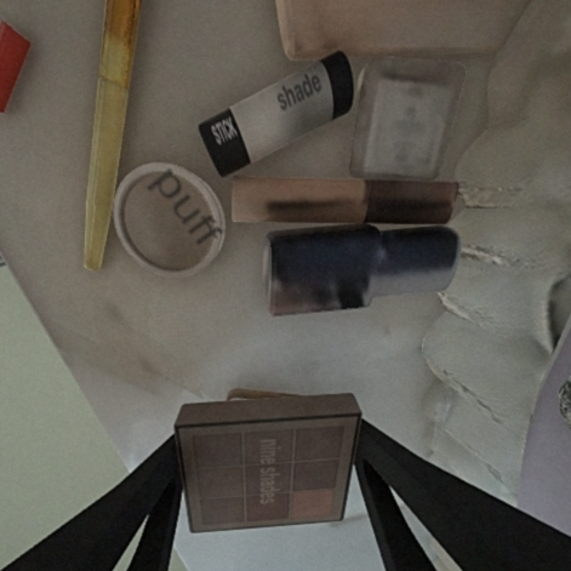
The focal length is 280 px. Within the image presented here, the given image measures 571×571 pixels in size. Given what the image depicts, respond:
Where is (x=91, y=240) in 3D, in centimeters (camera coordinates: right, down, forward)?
(-9.3, -1.7, 13.2)

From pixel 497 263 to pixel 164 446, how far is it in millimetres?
162

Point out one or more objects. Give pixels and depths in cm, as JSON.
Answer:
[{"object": "white tube", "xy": [312, 109], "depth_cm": 12.2}, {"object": "brown eyeshadow palette", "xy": [224, 478], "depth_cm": 9.1}, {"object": "peach concealer tube", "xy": [263, 204], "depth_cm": 12.9}, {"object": "navy bottle", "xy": [308, 269], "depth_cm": 12.7}, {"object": "powder puff", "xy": [176, 220], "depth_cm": 12.8}, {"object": "yellow makeup brush", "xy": [118, 47], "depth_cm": 11.8}]

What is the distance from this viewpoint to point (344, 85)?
121 mm

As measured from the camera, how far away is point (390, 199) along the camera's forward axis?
0.14m

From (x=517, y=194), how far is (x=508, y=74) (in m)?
0.05

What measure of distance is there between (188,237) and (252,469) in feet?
0.33

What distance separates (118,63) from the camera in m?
0.12

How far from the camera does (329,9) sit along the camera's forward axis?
0.12 metres

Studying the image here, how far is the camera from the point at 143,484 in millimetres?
63

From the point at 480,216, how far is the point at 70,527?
0.18m

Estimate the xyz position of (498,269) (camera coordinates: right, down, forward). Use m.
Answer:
(0.098, -0.003, 0.139)

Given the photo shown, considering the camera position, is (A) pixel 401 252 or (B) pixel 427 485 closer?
(B) pixel 427 485

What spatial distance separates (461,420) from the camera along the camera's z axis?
15.9 cm

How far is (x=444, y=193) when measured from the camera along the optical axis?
138 mm

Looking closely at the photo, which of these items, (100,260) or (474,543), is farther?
(100,260)

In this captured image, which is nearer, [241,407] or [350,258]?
[241,407]

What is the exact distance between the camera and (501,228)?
134 millimetres
